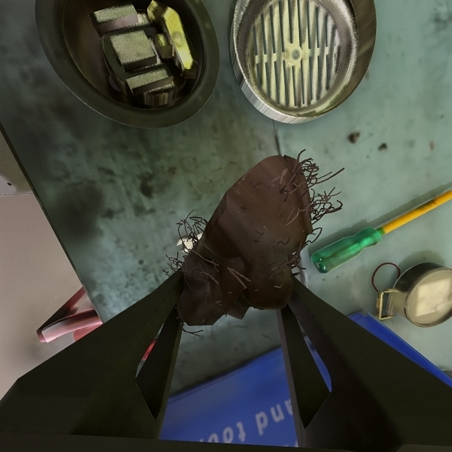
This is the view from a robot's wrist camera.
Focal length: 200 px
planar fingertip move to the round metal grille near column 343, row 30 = right 3.7 in, up 5.5 in
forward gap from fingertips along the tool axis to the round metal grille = 6.2 in
